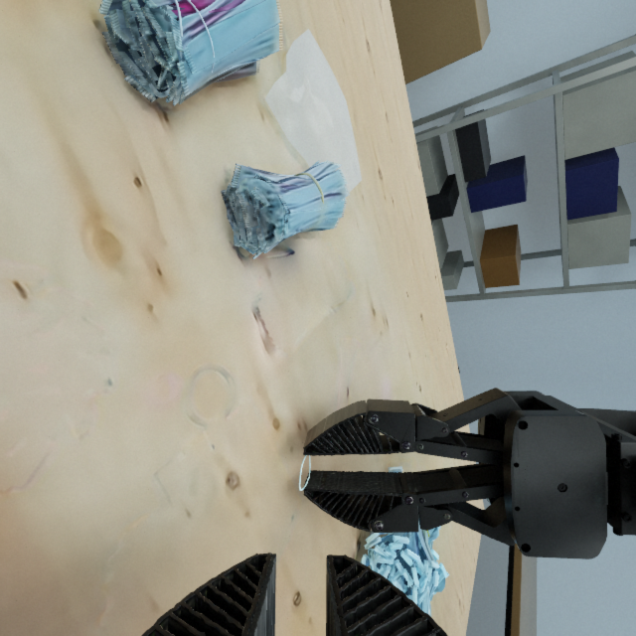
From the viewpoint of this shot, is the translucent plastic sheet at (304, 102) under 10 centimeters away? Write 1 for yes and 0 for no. 0
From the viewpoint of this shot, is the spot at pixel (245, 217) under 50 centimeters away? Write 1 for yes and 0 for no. 1
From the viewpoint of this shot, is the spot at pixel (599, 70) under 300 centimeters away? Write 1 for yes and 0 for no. 1
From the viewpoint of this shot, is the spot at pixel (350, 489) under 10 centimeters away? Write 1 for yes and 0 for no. 0
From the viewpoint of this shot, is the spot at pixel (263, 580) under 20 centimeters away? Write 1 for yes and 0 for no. 1
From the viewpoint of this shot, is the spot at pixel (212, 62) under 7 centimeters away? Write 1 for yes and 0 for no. 0
